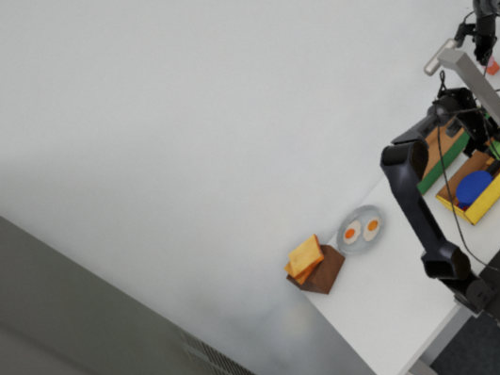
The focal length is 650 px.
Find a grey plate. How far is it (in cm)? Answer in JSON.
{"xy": [363, 211], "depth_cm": 210.5}
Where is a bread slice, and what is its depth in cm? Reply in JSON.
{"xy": [301, 256], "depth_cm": 201.3}
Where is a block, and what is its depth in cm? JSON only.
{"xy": [329, 265], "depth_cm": 199.3}
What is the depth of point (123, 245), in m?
1.866
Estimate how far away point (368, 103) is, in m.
2.048
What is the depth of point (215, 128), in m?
1.868
